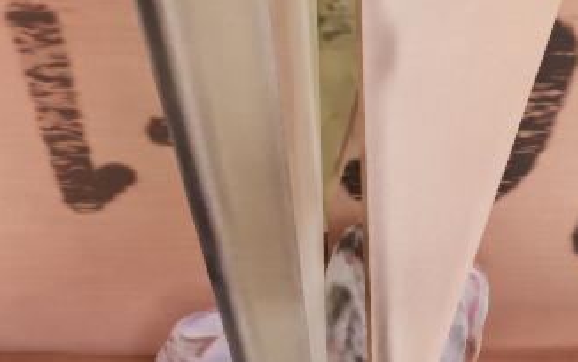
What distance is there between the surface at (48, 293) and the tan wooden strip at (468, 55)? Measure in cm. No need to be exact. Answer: That's roughly 33 cm.
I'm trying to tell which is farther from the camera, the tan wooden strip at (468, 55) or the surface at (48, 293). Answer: My answer is the surface at (48, 293).
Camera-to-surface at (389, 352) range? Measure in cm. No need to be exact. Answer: The surface at (389, 352) sits about 13 cm away.
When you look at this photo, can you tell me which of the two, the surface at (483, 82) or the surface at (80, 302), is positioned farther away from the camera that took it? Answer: The more distant is the surface at (80, 302).
